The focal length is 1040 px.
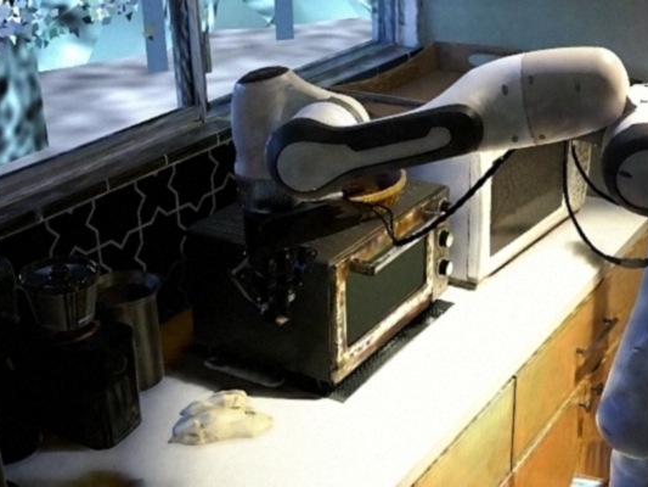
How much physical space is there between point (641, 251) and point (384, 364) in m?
0.905

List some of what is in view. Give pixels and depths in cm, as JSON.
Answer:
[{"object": "coffee grinder", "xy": [58, 300], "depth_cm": 157.4}]

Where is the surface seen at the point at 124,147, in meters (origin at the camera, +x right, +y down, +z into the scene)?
(-0.373, -0.179, 1.939)

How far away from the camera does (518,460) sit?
1998mm

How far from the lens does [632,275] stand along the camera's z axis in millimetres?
2439

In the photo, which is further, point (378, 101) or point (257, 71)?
point (378, 101)

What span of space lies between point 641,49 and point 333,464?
134.2 cm

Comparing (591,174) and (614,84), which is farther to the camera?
(591,174)

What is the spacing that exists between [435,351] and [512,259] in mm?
424

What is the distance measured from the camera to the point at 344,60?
259.2 centimetres

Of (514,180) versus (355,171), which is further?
(514,180)

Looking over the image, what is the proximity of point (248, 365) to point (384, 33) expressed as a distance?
122.4 cm

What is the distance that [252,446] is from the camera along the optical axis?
1.637m

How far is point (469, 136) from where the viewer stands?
3.872 ft

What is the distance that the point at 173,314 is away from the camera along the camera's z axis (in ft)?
6.731

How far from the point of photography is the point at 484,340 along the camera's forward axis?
1.933 m

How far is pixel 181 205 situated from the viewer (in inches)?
79.09

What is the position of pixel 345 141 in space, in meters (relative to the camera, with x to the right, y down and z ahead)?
(0.025, -0.118, 1.199)
